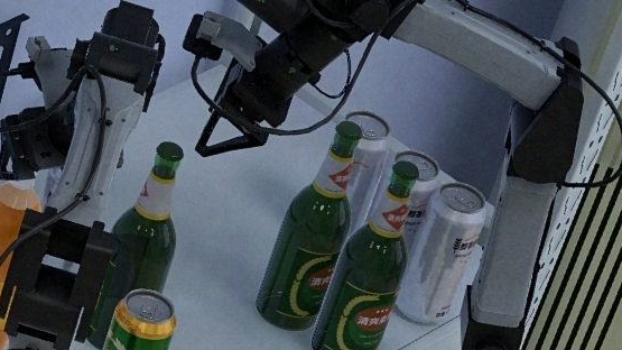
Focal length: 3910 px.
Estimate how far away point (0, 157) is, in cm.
402.9
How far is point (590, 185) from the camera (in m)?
4.096
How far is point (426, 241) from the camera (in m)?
4.412
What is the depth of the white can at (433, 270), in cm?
453.0
